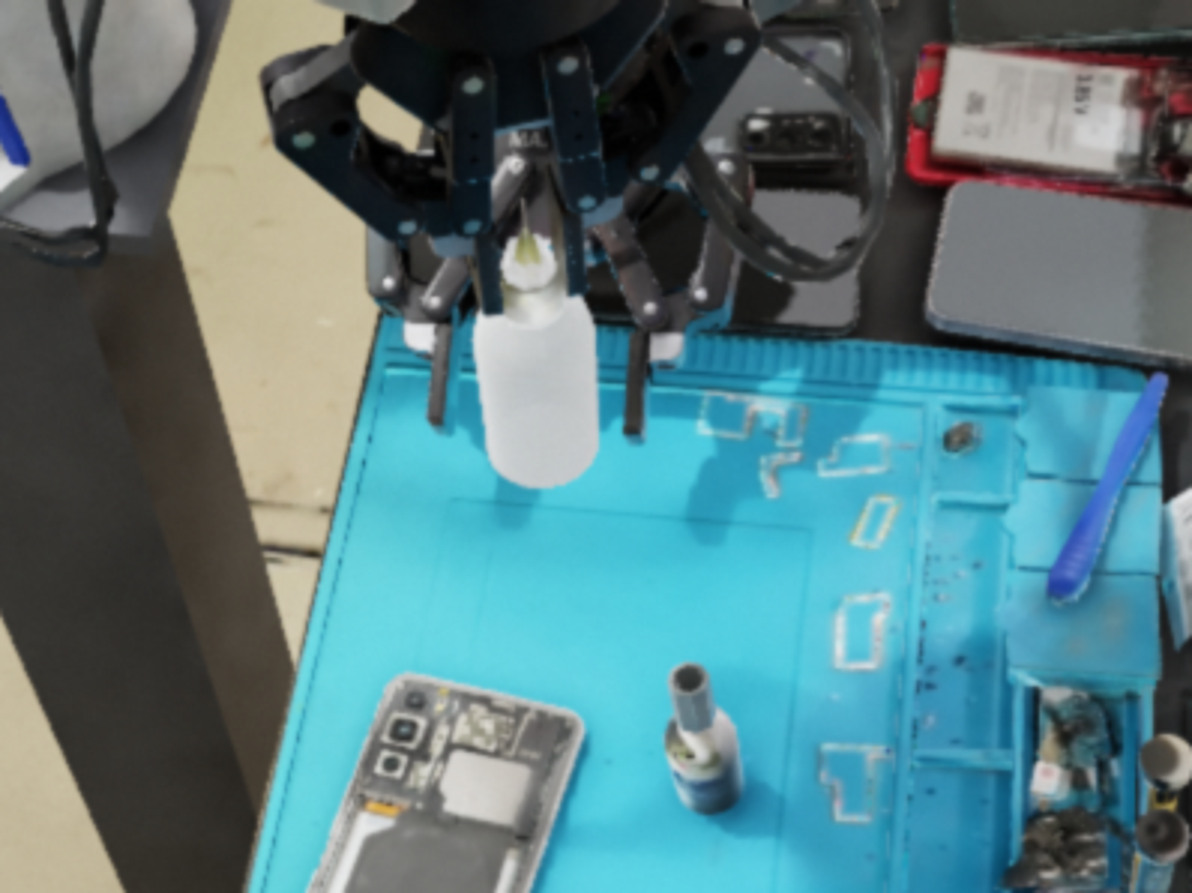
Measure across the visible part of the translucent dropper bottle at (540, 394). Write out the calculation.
Real span: about 3.5 cm
Opposite edges: (482, 402), (595, 387)
Apparent span = sqrt((595 - 482)^2 + (402 - 387)^2) = 114 px
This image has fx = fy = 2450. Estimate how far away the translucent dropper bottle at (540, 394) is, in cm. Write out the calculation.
Depth = focal length * real span / apparent span = 2450 * 3.5 / 114 = 75.2 cm
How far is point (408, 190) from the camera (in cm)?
68.0
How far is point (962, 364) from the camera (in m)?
0.935
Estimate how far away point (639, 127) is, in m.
0.683
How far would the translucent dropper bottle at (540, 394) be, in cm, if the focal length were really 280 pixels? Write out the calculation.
Depth = focal length * real span / apparent span = 280 * 3.5 / 114 = 8.6 cm
